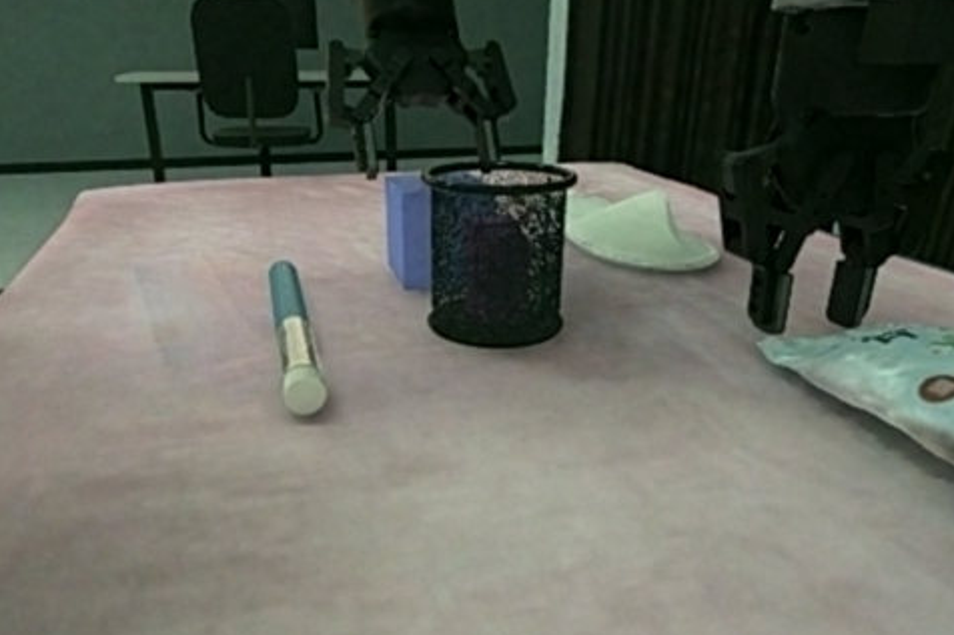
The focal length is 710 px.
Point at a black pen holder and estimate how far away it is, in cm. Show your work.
Position in the image: (534, 333)
Endpoints: (431, 254), (563, 254)
Size in the image = 563 - 431 = 132 px
Actual size: about 7.7 cm
Distance from the camera = focal length * actual size / size in the image = 710 * 7.7 / 132 = 41.4 cm
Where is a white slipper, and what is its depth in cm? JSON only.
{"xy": [608, 231], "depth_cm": 60.1}
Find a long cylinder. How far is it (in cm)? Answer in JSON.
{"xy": [297, 325], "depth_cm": 38.8}
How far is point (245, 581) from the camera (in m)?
0.231
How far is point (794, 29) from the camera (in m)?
0.360
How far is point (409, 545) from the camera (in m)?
0.248
